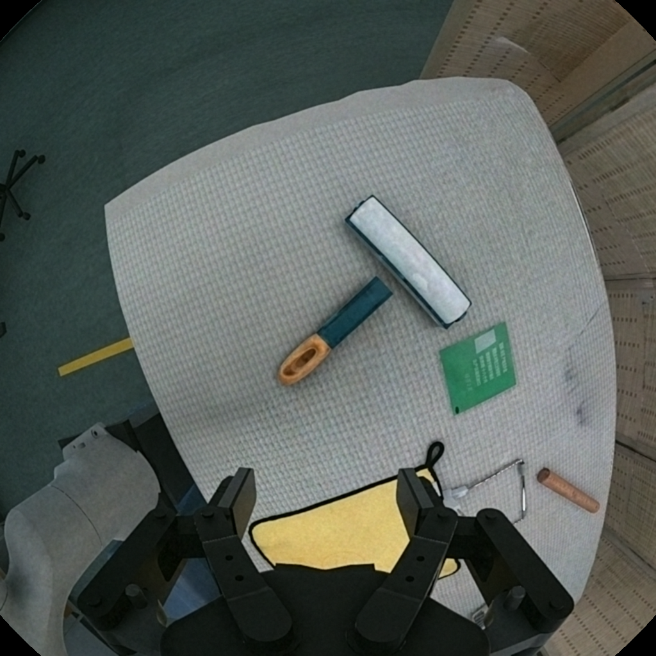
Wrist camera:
Q: Please tell me the depth of the lint roller at [399, 239] as seen from the camera.
[a] 28 cm
[b] 19 cm
A: [a] 28 cm
Q: From the camera, how far is pixel [596, 384]?
[a] 24 cm
[b] 34 cm
A: [b] 34 cm
Q: From this vantage point, how far off is the green flat packet at [467, 373]?
[a] 22 cm
[b] 52 cm
[c] 34 cm
A: [c] 34 cm
Q: whats closer to the camera pixel [168, 521] or the brown wooden stick at [565, 491]
[a] pixel [168, 521]
[b] the brown wooden stick at [565, 491]
A: [a] pixel [168, 521]
Q: Which is closer to where the photo was taken from, pixel [94, 453] or pixel [500, 467]?
[a] pixel [94, 453]
[b] pixel [500, 467]
A: [a] pixel [94, 453]
